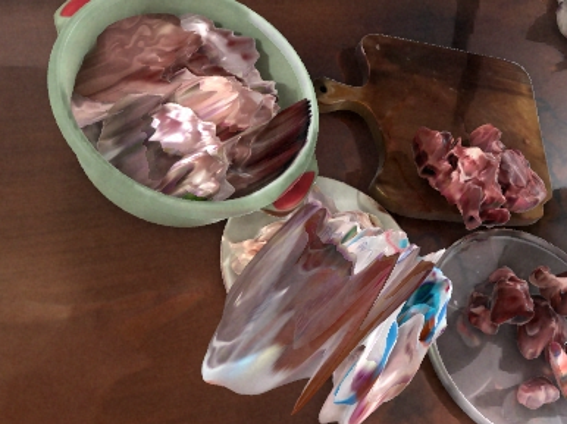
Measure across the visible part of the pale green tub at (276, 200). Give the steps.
Real span ≈ 27.9 cm
Edge pixels: (53, 113), (318, 113)
Span in pixels = 318 − 53 = 265 px
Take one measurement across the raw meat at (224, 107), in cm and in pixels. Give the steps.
Real span ≈ 10.9 cm
Edge pixels: (169, 80), (261, 126)
Span in pixels = √((261 − 169)² + (126 − 80)²) = 103 px
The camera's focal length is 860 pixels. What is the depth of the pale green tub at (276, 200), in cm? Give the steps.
Depth = focal length × real span ÷ span in pixels = 860 × 27.9 ÷ 265 = 90.5 cm
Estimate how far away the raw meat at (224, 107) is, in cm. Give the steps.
Depth = focal length × real span ÷ span in pixels = 860 × 10.9 ÷ 103 = 91.0 cm
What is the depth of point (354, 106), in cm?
109.0
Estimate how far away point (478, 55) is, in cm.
118.9
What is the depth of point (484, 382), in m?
1.000
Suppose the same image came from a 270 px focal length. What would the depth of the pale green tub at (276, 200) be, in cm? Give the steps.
Depth = focal length × real span ÷ span in pixels = 270 × 27.9 ÷ 265 = 28.4 cm
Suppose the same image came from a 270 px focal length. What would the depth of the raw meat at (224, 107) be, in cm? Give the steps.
Depth = focal length × real span ÷ span in pixels = 270 × 10.9 ÷ 103 = 28.6 cm
